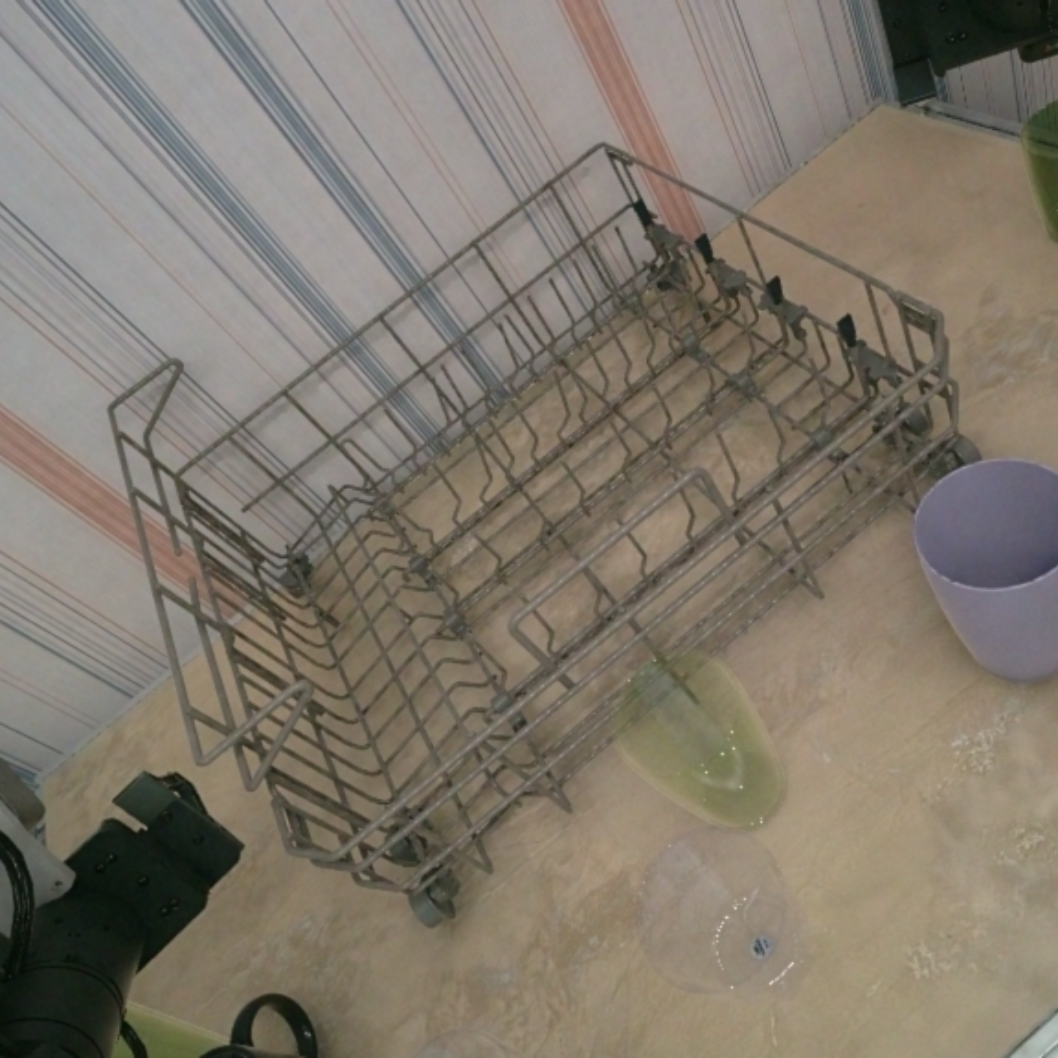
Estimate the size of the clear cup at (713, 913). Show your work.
True size ≈ 10.5 cm
Edges: (674, 838), (763, 1006)
Apparent size = sqrt((763 - 674)^2 + (1006 - 838)^2) = 190 px
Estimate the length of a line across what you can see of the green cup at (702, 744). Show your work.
True size ≈ 7.1 cm
Edges: (657, 790), (749, 698)
Apparent size = sqrt((749 - 657)^2 + (790 - 698)^2) = 130 px
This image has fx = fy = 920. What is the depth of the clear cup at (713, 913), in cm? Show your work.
Depth = focal length * true size / apparent size = 920 * 10.5 / 190 = 50.8 cm
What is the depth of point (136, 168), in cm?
71.9
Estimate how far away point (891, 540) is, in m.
0.66
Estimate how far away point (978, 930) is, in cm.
49.4
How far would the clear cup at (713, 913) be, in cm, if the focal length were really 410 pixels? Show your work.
Depth = focal length * true size / apparent size = 410 * 10.5 / 190 = 22.7 cm
